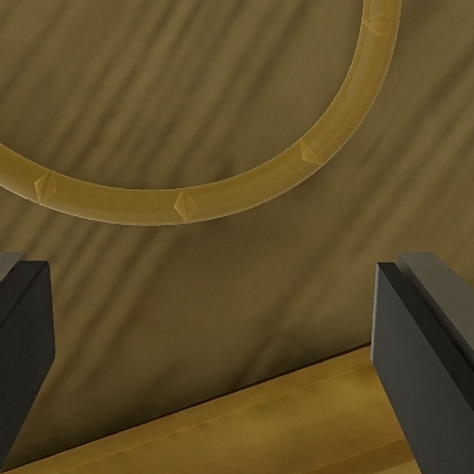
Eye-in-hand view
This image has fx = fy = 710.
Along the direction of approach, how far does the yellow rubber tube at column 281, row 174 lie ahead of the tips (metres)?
0.096 m
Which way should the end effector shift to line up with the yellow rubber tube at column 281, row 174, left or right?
Right
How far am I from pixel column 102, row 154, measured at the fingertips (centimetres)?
10.8 cm
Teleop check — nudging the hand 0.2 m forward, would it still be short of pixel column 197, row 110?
No
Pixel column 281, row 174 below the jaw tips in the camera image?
No
